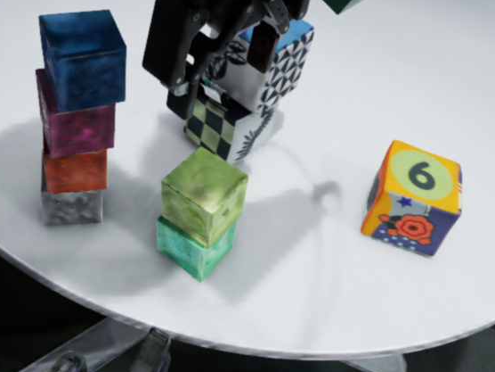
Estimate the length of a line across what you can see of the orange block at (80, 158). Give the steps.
Actual size ≈ 5.2 cm
Edges: (43, 160), (106, 158)
Size in pixels = √((106 - 43)² + (160 - 158)²) = 63 px
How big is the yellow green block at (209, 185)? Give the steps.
Actual size ≈ 7.2 cm
Edges: (179, 228), (227, 162)
Size in pixels = √((227 - 179)² + (228 - 162)²) = 82 px
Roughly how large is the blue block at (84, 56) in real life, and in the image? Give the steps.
Actual size ≈ 7.5 cm
Edges: (78, 11), (92, 107)
Size in pixels = √((92 - 78)² + (107 - 11)²) = 97 px
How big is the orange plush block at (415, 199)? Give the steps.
Actual size ≈ 10.1 cm
Edges: (398, 245), (433, 153)
Size in pixels = √((433 - 398)² + (245 - 153)²) = 98 px
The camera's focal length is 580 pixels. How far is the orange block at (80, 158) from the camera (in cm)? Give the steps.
Depth = focal length × actual size / size in pixels = 580 × 5.2 / 63 = 47.9 cm
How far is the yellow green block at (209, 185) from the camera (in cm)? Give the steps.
Depth = focal length × actual size / size in pixels = 580 × 7.2 / 82 = 50.9 cm
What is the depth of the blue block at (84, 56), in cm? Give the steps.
Depth = focal length × actual size / size in pixels = 580 × 7.5 / 97 = 44.8 cm
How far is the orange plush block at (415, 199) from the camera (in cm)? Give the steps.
Depth = focal length × actual size / size in pixels = 580 × 10.1 / 98 = 59.8 cm
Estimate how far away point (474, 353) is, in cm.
136.5
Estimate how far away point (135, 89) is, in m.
0.722
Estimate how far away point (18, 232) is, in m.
0.551
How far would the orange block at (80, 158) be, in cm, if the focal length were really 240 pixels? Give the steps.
Depth = focal length × actual size / size in pixels = 240 × 5.2 / 63 = 19.8 cm
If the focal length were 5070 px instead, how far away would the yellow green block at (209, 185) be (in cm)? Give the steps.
Depth = focal length × actual size / size in pixels = 5070 × 7.2 / 82 = 445.2 cm
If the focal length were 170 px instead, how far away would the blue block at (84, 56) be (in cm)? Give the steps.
Depth = focal length × actual size / size in pixels = 170 × 7.5 / 97 = 13.1 cm
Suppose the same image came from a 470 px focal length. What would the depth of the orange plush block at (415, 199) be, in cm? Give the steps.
Depth = focal length × actual size / size in pixels = 470 × 10.1 / 98 = 48.4 cm
